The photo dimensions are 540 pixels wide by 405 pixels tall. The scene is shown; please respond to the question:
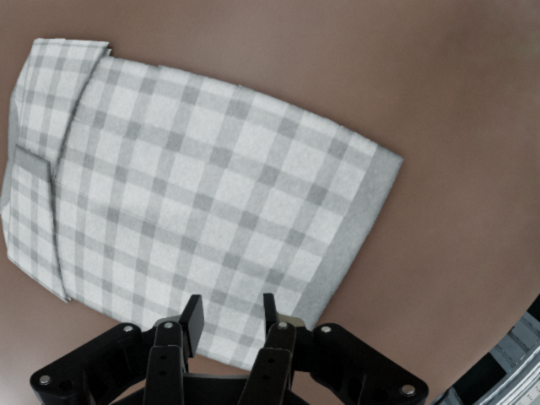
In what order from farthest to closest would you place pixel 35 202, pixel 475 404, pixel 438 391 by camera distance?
pixel 475 404 → pixel 438 391 → pixel 35 202

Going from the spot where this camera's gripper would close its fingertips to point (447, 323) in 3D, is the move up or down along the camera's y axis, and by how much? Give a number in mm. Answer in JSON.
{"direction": "down", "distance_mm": 76}

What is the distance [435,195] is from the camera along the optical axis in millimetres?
217

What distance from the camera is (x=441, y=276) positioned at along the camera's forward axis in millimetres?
234

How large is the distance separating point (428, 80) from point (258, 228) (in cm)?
19.8

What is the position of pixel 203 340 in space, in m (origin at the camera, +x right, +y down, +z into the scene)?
(-0.069, 0.143, 0.251)

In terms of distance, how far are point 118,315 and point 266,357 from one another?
0.807 ft

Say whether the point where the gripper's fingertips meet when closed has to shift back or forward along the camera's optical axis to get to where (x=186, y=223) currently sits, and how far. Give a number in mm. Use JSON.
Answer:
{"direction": "forward", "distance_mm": 67}

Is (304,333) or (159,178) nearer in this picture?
(304,333)

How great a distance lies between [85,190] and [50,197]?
0.163ft

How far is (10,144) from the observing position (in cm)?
21.4

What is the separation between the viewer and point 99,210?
0.225m

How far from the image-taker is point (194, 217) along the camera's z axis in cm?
22.3

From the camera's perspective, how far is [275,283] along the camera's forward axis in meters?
0.233

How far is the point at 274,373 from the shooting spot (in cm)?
7.5

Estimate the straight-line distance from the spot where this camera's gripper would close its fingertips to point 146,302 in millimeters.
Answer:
140

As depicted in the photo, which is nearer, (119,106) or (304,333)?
(304,333)

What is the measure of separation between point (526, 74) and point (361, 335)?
1.135 ft

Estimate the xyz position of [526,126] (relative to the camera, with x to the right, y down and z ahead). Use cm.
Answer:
(28.2, -8.4, 19.5)

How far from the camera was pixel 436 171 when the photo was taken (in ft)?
0.695

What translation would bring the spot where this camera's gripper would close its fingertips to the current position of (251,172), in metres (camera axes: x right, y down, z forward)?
(0.008, -0.088, 0.056)

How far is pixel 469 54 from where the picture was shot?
18.5 cm

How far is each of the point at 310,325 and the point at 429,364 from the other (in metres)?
0.187

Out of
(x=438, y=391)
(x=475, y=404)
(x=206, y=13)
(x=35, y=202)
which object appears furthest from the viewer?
(x=475, y=404)

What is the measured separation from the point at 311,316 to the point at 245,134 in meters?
0.175

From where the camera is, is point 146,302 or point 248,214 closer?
point 248,214

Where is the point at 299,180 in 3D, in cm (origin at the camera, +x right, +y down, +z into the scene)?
(2.3, -1.7, 21.3)
